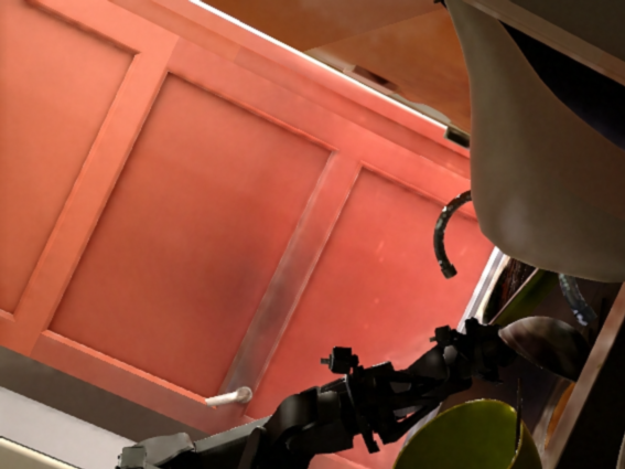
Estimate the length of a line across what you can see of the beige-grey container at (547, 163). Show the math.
Physical size ≈ 14.1 cm
Endpoints: (488, 239), (582, 120)
Apparent size = √((582 − 488)² + (239 − 120)²) = 152 px
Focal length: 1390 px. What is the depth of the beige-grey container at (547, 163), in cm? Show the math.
Distance = focal length × physical size ÷ apparent size = 1390 × 14.1 ÷ 152 = 128.9 cm
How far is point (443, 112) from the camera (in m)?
2.351
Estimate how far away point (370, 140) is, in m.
3.285
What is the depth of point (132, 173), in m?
3.199
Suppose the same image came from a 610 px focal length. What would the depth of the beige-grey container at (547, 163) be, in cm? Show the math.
Distance = focal length × physical size ÷ apparent size = 610 × 14.1 ÷ 152 = 56.6 cm
